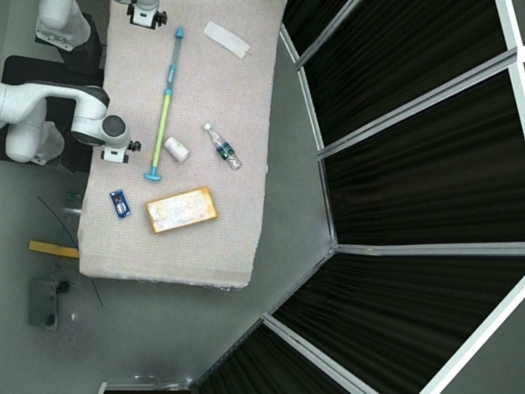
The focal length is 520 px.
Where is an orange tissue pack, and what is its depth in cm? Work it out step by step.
Location: (184, 215)
Endpoints: (149, 219), (213, 201)
Size in the image = √((213 - 149)² + (219 - 201)²) = 66 px
Actual size ≈ 27.3 cm
Distance = focal length × actual size / size in the image = 520 × 27.3 / 66 = 215.1 cm
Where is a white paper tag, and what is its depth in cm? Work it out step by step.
Location: (236, 44)
Endpoints: (206, 25), (246, 52)
Size in the image = √((246 - 206)² + (52 - 25)²) = 48 px
Actual size ≈ 20.8 cm
Distance = focal length × actual size / size in the image = 520 × 20.8 / 48 = 225.3 cm
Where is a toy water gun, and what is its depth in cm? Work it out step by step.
Location: (172, 65)
Endpoints: (168, 94), (180, 26)
Size in the image = √((180 - 168)² + (94 - 26)²) = 69 px
Actual size ≈ 30.8 cm
Distance = focal length × actual size / size in the image = 520 × 30.8 / 69 = 232.1 cm
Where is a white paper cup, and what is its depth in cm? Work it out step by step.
Location: (176, 148)
Endpoints: (167, 139), (185, 157)
Size in the image = √((185 - 167)² + (157 - 139)²) = 25 px
Actual size ≈ 11.5 cm
Distance = focal length × actual size / size in the image = 520 × 11.5 / 25 = 239.2 cm
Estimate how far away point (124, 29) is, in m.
2.272
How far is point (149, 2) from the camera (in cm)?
173.3
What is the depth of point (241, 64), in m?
2.326
